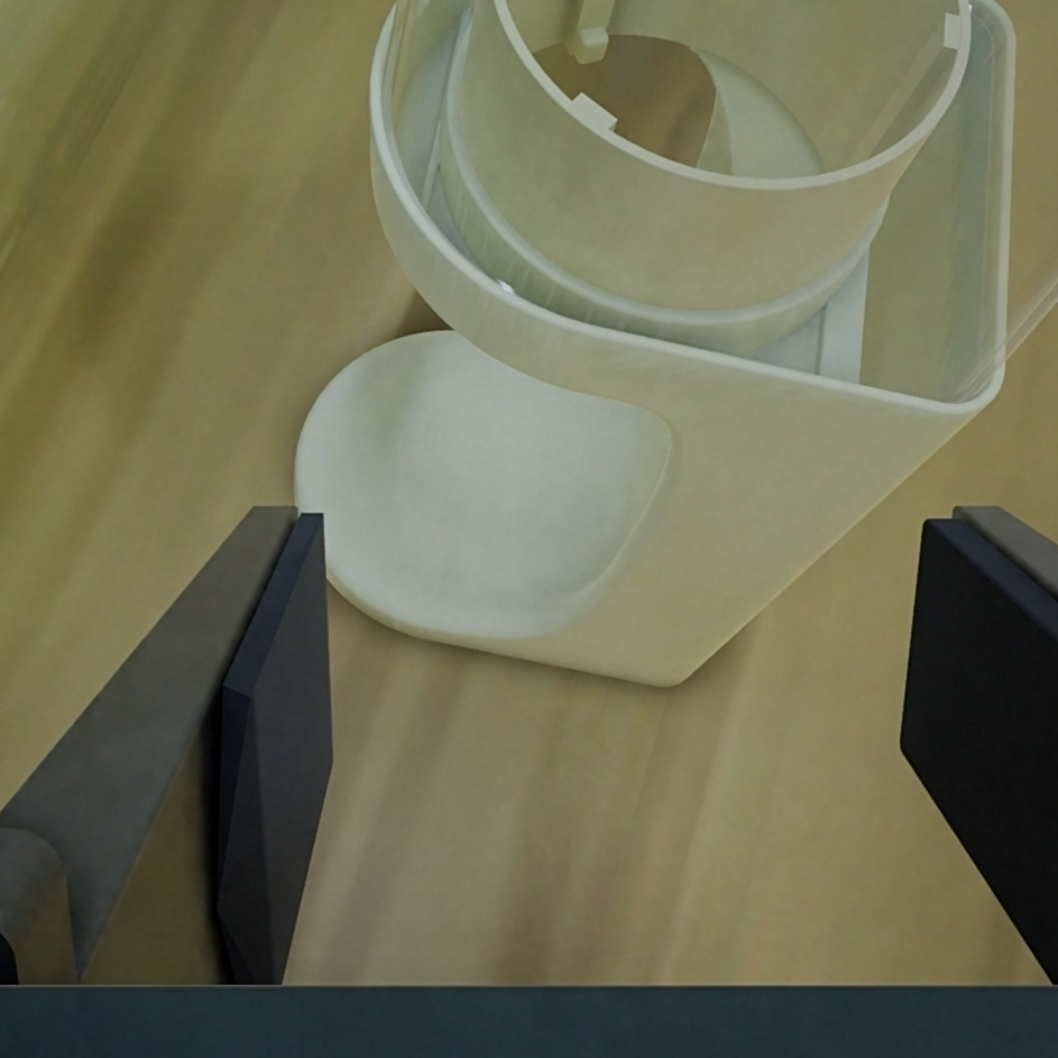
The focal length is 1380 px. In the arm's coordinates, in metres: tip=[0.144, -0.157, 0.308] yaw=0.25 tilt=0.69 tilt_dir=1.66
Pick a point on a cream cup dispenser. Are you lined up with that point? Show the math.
Cream cup dispenser: at (742, 466)
Where the gripper would land if lowered straight down: (396, 937)
Error right in the picture ≈ 0.056 m
Error up in the picture ≈ 0.080 m
Picture right, in the arm's axes = (cos(yaw), sin(yaw)) = (cos(0.25), sin(0.25)) = (0.969, 0.247)
Picture up, in the arm's axes = (-sin(yaw), cos(yaw)) = (-0.247, 0.969)
Move = error right × picture right + error up × picture up = 0.056 × (0.969, 0.247) + 0.080 × (-0.247, 0.969) = (0.035, 0.091) m
Target = tip + move = (0.144, -0.157) + (0.035, 0.091) = (0.179, -0.066) m
Length of the move = √(0.035² + 0.091²) = 0.097 m
Lined up (within 0.02 m)? 0.097 ≥ 0.02, so no
